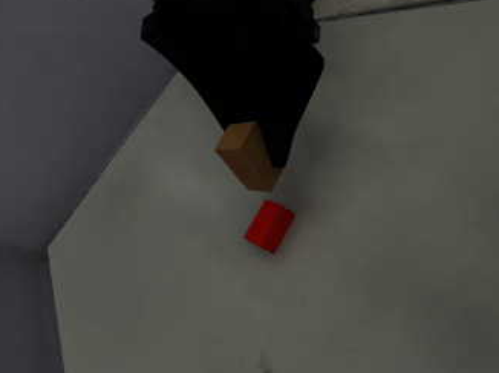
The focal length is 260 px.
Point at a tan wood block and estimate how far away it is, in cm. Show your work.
Pixel: (253, 162)
Endpoints: (228, 127), (275, 186)
Apparent size = √((275 − 228)² + (186 − 127)²) = 75 px
Actual size ≈ 5.7 cm
Distance = focal length × actual size ÷ apparent size = 260 × 5.7 ÷ 75 = 19.8 cm
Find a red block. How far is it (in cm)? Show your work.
Pixel: (265, 228)
Endpoints: (254, 244), (278, 203)
Apparent size = √((278 − 254)² + (244 − 203)²) = 48 px
Actual size ≈ 5.1 cm
Distance = focal length × actual size ÷ apparent size = 260 × 5.1 ÷ 48 = 27.6 cm
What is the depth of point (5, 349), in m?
0.473
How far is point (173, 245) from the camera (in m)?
0.399
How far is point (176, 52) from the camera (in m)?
0.172
